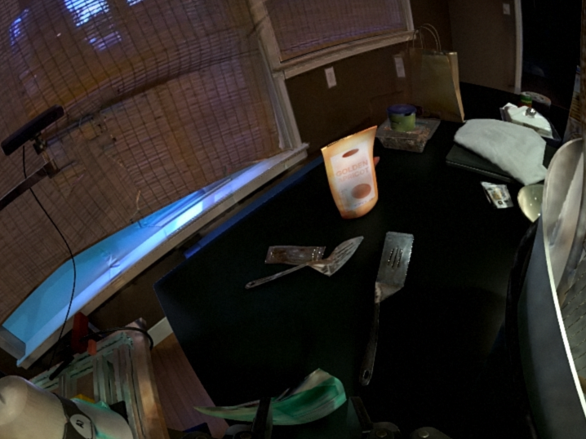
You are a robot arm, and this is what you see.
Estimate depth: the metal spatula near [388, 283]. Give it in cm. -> The depth is 45.8 centimetres.
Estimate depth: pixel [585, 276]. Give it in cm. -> The depth is 14.7 centimetres.
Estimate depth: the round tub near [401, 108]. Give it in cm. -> The depth is 73.0 centimetres.
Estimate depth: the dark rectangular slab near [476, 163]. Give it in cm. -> The depth is 60.3 centimetres.
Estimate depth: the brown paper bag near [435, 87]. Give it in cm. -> The depth is 78.3 centimetres.
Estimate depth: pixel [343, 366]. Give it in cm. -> The depth is 37.0 centimetres.
